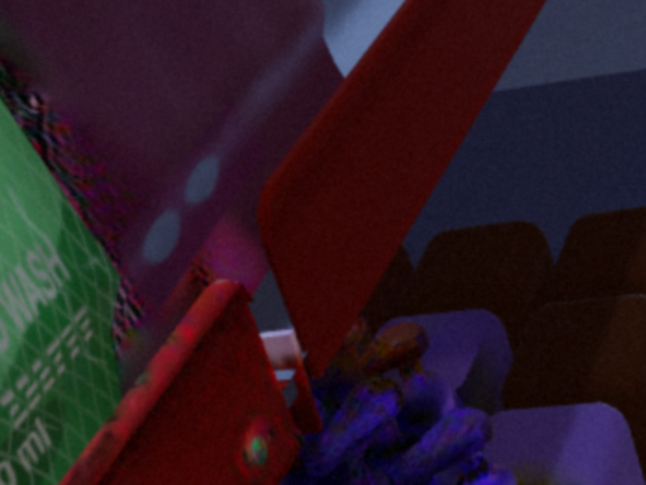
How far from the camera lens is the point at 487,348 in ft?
2.54

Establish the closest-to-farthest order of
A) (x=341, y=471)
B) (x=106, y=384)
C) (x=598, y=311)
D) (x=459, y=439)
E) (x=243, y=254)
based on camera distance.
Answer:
(x=106, y=384), (x=243, y=254), (x=459, y=439), (x=341, y=471), (x=598, y=311)

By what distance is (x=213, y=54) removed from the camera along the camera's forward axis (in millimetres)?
404

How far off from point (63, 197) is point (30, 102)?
2.1 centimetres

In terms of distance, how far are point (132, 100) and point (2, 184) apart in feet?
0.16

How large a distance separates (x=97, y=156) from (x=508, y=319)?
18.74 inches

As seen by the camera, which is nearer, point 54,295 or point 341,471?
point 54,295

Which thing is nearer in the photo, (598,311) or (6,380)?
(6,380)

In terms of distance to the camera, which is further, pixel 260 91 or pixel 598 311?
pixel 598 311

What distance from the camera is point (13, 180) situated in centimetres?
33.6

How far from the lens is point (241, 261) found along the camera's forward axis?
43.0 cm

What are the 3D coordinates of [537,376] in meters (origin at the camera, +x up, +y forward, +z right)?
(-0.057, 0.727, 0.090)

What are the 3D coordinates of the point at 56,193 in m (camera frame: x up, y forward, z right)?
(0.010, 0.348, -0.053)

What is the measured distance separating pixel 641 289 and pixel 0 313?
50.1 cm

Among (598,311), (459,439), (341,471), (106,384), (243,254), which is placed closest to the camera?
(106,384)

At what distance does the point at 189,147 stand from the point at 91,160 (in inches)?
1.39

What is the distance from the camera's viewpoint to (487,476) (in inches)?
25.17

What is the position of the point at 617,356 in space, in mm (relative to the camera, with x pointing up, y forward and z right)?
(-48, 720, 123)

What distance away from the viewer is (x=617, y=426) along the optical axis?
0.69 metres

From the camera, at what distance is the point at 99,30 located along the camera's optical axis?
1.205 feet

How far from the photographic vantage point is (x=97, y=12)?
368mm

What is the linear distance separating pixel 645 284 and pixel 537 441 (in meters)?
0.13

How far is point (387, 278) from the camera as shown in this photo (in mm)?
867
